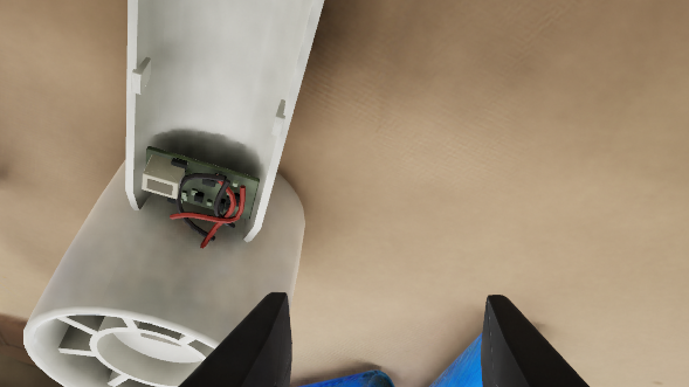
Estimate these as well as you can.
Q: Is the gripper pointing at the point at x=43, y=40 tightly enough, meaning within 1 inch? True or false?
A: false
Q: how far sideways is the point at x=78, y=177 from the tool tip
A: Should be 3.4 inches to the left.
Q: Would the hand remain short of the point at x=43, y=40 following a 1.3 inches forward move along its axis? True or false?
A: true
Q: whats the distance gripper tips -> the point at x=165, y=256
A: Distance is 2.1 inches.
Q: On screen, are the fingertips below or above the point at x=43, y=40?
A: In the 2D image, the fingertips are below the point at x=43, y=40.
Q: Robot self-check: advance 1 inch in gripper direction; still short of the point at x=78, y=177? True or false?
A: true
